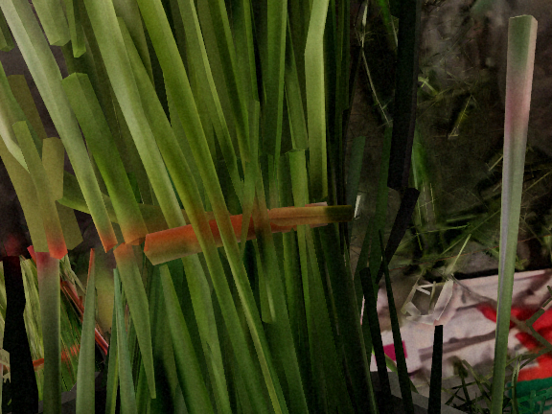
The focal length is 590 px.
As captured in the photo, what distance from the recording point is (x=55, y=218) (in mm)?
126

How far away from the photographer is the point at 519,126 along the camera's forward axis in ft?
0.416

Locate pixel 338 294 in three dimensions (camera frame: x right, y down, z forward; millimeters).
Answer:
(16, 22, 148)

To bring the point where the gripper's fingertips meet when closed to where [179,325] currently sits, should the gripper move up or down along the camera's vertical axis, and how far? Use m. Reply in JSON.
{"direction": "up", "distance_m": 0.031}

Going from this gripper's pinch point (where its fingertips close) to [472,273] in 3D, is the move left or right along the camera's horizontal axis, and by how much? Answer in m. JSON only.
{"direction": "right", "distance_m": 0.201}

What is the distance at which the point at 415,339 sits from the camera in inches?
22.98

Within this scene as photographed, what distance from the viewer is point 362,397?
0.493ft

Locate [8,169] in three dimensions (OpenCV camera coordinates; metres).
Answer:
(-0.062, -0.009, 0.133)

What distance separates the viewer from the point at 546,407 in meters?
0.581

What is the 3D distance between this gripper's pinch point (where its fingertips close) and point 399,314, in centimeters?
42.7

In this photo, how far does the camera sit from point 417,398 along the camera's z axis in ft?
0.516

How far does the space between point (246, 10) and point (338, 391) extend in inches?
3.62

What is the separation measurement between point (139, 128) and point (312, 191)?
0.147 ft

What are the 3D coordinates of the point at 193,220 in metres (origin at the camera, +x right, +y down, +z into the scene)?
(-0.018, 0.003, 0.129)

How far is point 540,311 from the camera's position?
566 mm

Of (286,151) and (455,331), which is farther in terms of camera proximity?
(455,331)

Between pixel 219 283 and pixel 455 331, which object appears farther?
pixel 455 331

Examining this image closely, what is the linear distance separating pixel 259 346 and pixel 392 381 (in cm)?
5.6

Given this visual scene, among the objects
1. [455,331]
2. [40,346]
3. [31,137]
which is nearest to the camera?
[31,137]

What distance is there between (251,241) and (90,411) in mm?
53

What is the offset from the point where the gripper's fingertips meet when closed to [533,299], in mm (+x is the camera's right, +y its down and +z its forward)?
(257, 31, 391)

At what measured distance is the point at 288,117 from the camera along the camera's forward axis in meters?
0.144

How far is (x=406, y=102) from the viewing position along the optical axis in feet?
0.469

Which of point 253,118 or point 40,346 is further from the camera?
point 40,346

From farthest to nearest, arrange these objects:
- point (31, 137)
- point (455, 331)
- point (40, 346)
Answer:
point (455, 331) > point (40, 346) > point (31, 137)

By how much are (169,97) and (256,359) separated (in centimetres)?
6.5

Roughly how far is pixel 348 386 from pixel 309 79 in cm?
8.2
